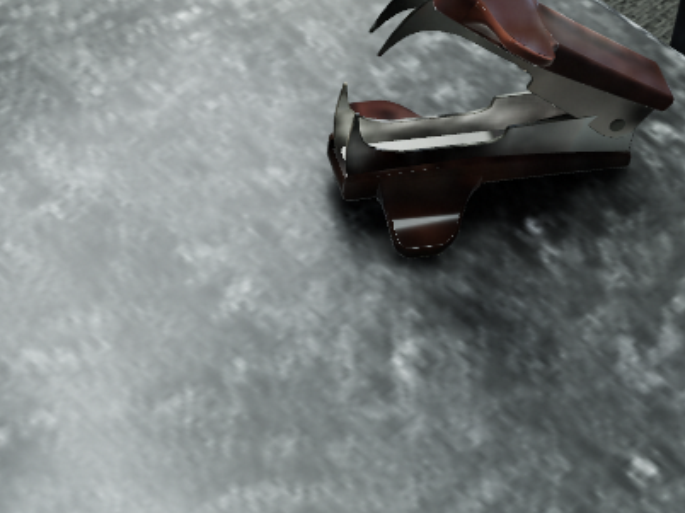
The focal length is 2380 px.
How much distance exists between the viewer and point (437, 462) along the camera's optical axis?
0.370 m

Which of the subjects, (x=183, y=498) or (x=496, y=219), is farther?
(x=496, y=219)

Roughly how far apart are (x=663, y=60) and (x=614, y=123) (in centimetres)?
3.5

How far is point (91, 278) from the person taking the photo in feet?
1.283

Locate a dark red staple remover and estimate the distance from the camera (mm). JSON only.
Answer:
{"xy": [564, 125], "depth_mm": 406}

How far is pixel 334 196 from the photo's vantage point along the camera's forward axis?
0.408m

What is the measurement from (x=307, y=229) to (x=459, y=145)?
29mm

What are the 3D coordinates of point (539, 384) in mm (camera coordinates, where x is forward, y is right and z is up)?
(382, 32, -21)

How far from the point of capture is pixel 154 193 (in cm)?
40.5

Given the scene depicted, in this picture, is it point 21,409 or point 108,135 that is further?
point 108,135

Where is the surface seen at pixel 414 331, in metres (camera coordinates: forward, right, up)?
(0.388, 0.012, -0.012)

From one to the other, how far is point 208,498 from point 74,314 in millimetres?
43

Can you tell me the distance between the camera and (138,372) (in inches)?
14.89

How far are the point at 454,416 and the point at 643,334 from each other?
0.122ft

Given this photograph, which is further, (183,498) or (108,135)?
(108,135)

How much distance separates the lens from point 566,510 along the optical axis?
0.366m

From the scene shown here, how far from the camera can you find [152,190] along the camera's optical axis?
1.331ft

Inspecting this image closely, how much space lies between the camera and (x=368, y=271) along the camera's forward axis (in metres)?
0.397
